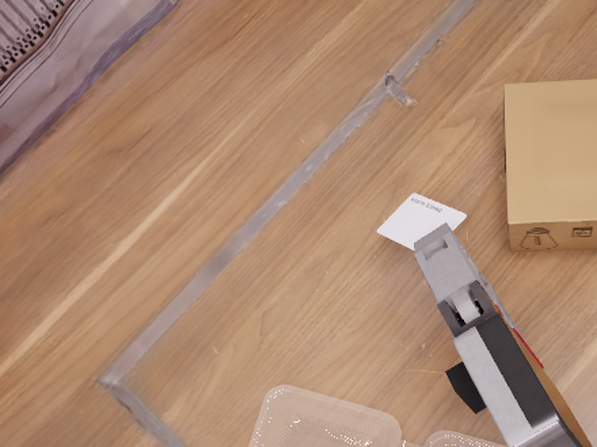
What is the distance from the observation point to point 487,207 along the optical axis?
42.95 inches

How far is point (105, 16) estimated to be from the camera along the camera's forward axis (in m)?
1.166

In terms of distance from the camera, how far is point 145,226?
114.8 cm

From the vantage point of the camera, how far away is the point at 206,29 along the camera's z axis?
1.232m

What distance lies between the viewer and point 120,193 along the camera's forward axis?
1169 millimetres

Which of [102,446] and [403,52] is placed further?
[403,52]

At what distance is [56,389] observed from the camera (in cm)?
109.4

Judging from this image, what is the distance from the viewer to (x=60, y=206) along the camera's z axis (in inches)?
46.28

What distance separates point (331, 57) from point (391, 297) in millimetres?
297

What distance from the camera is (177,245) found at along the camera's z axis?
1.133 metres

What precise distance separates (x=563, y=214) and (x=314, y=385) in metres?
0.299

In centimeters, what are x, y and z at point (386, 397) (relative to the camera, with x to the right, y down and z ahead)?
(8.7, 17.4, 103.4)

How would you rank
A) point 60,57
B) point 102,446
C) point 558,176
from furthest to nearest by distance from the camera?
point 60,57
point 102,446
point 558,176

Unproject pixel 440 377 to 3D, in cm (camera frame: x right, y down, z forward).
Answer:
(14.1, 15.3, 103.3)

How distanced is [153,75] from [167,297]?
27.8 cm

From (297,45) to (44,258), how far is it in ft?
1.241

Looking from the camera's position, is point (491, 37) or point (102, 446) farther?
point (491, 37)

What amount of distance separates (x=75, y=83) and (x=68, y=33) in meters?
0.080

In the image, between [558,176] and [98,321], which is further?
[98,321]

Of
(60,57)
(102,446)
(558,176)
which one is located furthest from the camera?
(60,57)

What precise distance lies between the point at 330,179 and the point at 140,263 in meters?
0.227

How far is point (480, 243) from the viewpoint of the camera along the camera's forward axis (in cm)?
107.8

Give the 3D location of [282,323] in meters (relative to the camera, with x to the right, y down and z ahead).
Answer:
(-0.016, 0.104, 1.080)
